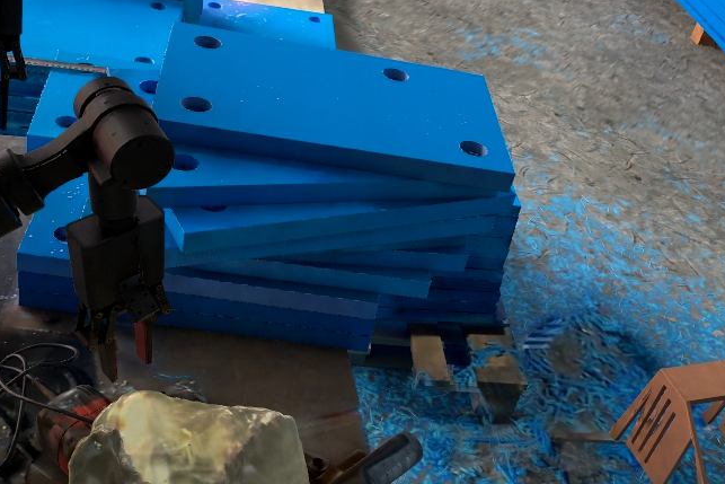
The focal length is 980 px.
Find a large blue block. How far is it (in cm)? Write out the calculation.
Position in the image: (360, 125)
Endpoints: (157, 79), (505, 139)
Apparent size = sqrt((505 - 157)**2 + (139 - 79)**2) = 353 px
Actual size ~ 49.7 cm
Distance = focal length * actual size / apparent size = 980 * 49.7 / 353 = 138.0 cm
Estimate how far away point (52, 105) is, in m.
1.648
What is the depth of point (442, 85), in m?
1.539
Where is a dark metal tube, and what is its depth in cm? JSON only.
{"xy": [373, 472], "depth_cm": 123.5}
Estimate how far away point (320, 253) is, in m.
1.380
